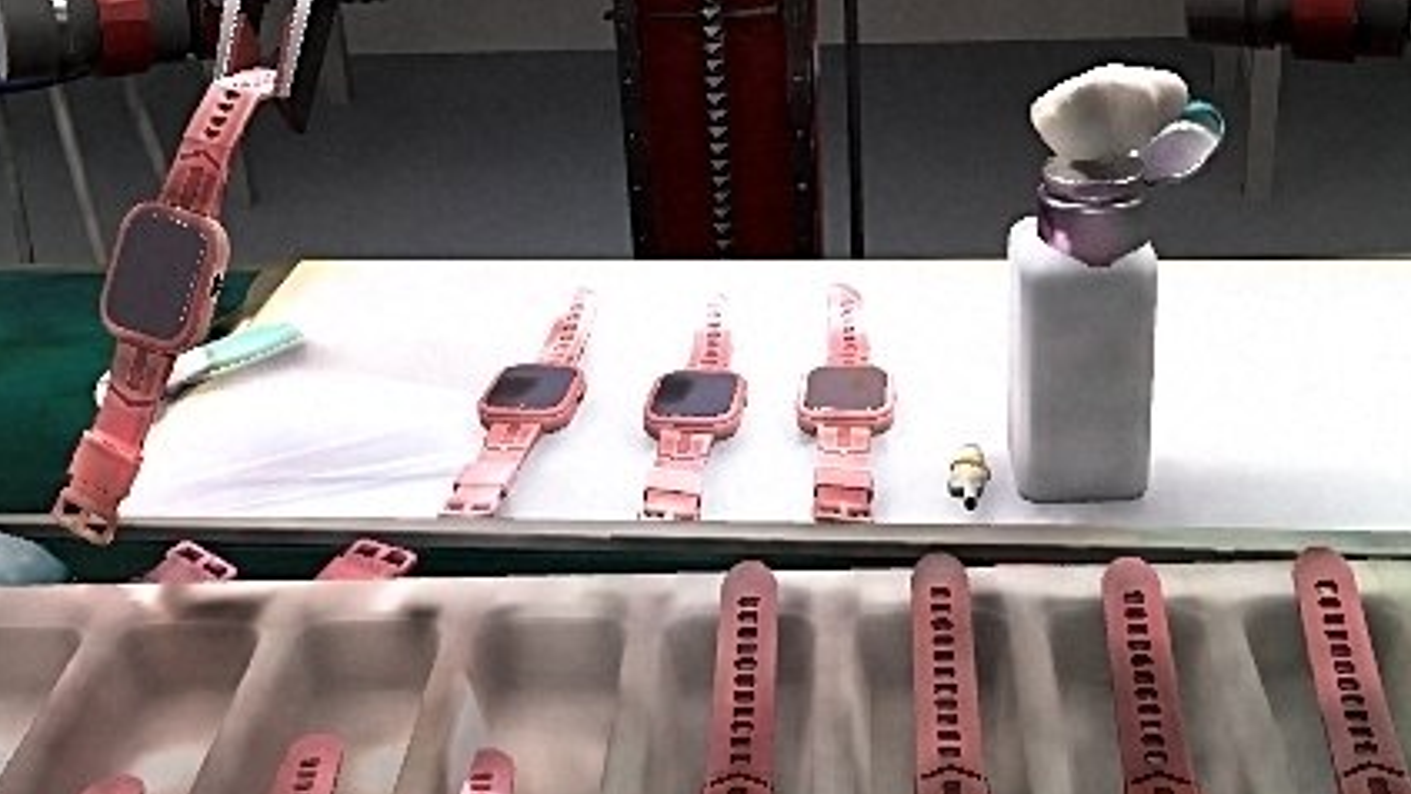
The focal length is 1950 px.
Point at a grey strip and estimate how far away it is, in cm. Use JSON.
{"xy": [925, 535], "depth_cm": 76.3}
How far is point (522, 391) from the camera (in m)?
0.899
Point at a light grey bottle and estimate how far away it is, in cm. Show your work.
Location: (1082, 251)
Endpoints: (1007, 277), (1156, 310)
Apparent span = √((1156 − 1007)² + (310 − 277)²) = 153 px
Physical span ≈ 5.9 cm
Depth = focal length × physical span ÷ apparent span = 1950 × 5.9 ÷ 153 = 75.2 cm
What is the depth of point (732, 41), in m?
1.389
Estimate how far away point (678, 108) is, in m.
1.418
